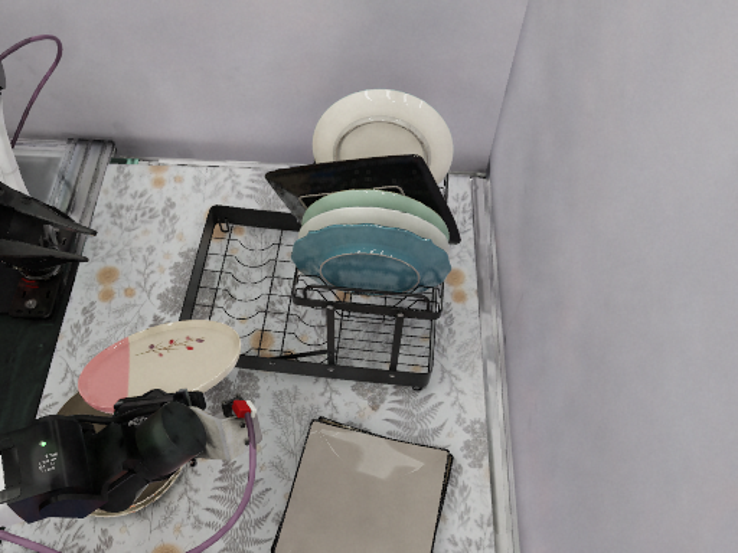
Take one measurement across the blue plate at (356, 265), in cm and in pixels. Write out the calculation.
Physical size ≈ 20.4 cm
Opposite edges: (292, 249), (451, 264)
Size in the image = √((451 − 292)² + (264 − 249)²) = 160 px
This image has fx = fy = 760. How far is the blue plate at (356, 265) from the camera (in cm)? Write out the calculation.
Depth = focal length × physical size ÷ size in the image = 760 × 20.4 ÷ 160 = 96.9 cm
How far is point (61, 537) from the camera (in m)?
1.08
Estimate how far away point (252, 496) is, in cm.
111.8
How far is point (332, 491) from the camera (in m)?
1.10
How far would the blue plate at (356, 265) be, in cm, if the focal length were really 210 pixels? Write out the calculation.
Depth = focal length × physical size ÷ size in the image = 210 × 20.4 ÷ 160 = 26.8 cm
